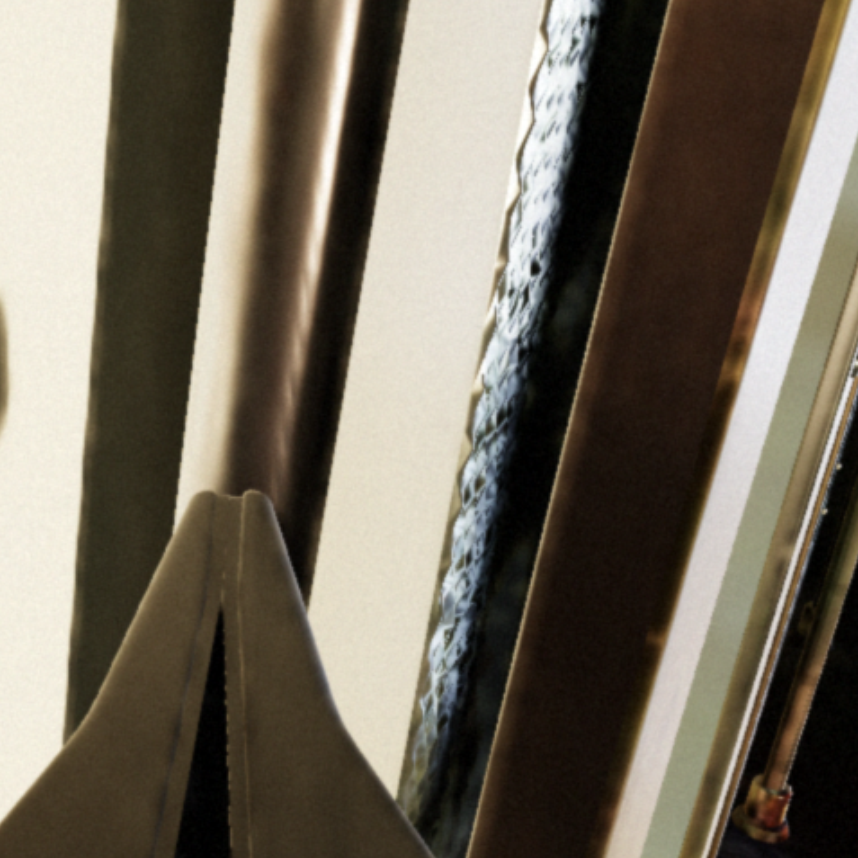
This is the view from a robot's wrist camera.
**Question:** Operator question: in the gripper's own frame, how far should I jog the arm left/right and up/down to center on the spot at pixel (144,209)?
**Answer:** 1.2 cm to the left / 1.1 cm up

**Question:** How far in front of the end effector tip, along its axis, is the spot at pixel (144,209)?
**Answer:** approximately 5.3 cm

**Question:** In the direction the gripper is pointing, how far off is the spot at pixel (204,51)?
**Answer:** approximately 6.3 cm

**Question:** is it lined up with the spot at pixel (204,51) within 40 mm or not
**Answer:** yes

